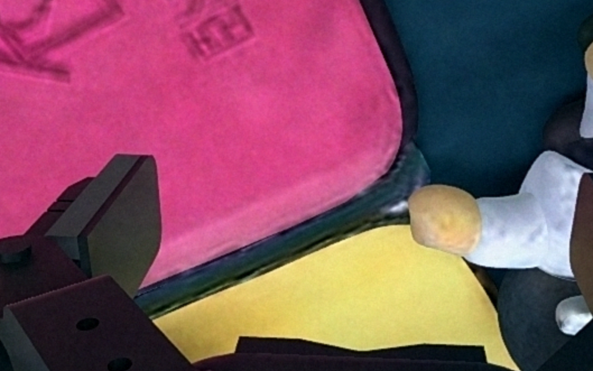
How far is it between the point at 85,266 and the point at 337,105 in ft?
0.612

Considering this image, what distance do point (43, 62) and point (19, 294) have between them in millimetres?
197

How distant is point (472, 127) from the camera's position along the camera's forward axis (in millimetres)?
306

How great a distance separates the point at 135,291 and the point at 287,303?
21.5 cm

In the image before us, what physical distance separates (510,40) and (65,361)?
243 millimetres

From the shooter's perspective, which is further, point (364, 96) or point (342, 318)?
point (342, 318)

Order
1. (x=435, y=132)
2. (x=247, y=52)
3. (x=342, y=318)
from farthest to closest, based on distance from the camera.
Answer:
(x=342, y=318) → (x=435, y=132) → (x=247, y=52)

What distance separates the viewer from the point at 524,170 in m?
0.319

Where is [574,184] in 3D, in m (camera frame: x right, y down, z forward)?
(0.104, 0.000, 0.268)

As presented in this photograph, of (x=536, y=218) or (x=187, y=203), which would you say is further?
(x=187, y=203)

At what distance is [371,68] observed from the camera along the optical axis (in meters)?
0.285

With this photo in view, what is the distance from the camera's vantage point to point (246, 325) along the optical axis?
0.360 metres

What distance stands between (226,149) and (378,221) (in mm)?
75

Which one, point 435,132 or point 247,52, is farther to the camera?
point 435,132

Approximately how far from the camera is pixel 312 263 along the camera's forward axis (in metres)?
0.340

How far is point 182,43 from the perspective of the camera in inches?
10.92

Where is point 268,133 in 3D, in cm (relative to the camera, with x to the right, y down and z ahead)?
(-1.1, -2.1, 30.0)

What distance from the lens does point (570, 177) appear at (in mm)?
269

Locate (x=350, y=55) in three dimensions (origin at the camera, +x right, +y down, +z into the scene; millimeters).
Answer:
(21, -50, 282)

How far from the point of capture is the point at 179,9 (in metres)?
0.270

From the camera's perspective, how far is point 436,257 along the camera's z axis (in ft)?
1.115

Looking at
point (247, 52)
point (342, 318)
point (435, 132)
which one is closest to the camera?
point (247, 52)
